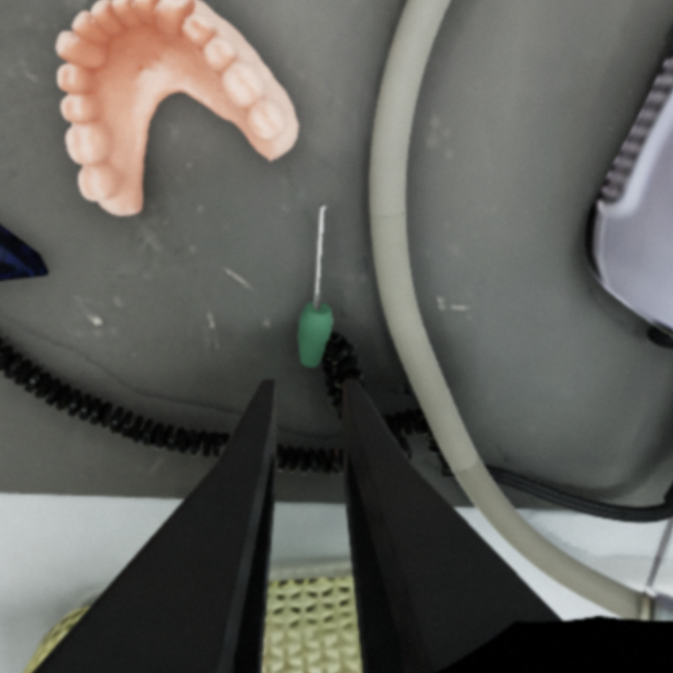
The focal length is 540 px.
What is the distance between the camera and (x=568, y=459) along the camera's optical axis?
0.214 metres

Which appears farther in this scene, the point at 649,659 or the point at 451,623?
the point at 451,623

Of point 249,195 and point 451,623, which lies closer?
point 451,623

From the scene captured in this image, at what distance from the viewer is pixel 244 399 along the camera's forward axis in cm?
19.2

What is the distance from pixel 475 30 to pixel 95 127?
0.106 meters

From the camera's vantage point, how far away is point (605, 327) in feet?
0.616

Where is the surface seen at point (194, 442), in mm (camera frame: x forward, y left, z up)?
(186, 48, -32)

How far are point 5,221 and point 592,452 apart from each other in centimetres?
21.4

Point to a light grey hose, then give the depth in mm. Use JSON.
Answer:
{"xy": [416, 34], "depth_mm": 125}

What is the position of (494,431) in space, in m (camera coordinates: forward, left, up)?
(0.206, -0.054, -0.029)

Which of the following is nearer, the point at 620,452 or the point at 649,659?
the point at 649,659

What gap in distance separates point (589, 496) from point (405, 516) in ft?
0.543

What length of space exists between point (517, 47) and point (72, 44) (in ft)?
0.385

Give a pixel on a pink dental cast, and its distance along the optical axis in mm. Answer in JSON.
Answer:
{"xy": [178, 56], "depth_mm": 130}

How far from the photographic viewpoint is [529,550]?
0.700 feet

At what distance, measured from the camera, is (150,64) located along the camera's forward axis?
132 mm

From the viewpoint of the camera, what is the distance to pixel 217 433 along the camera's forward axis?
192 millimetres

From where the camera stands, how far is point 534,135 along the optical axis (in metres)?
0.153

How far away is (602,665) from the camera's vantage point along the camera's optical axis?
0.016 m
